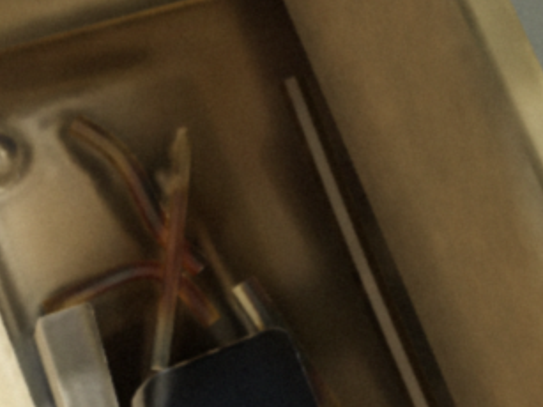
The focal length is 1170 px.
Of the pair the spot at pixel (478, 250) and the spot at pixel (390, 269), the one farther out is the spot at pixel (390, 269).
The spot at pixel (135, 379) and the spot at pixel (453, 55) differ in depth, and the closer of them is the spot at pixel (453, 55).
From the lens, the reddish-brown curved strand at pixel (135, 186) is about 26.1 centimetres away.
